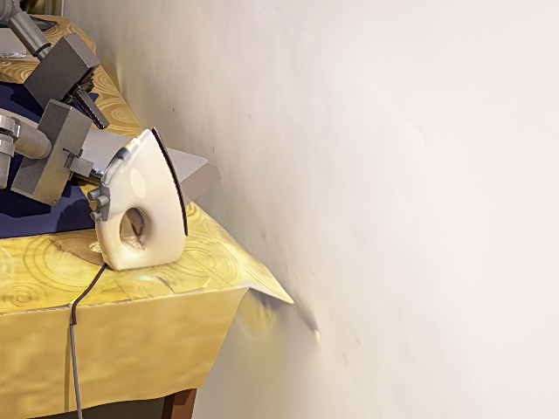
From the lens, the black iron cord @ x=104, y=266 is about 125 cm away.
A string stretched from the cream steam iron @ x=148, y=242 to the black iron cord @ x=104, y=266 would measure 8 cm.
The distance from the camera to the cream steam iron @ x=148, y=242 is 125 cm.
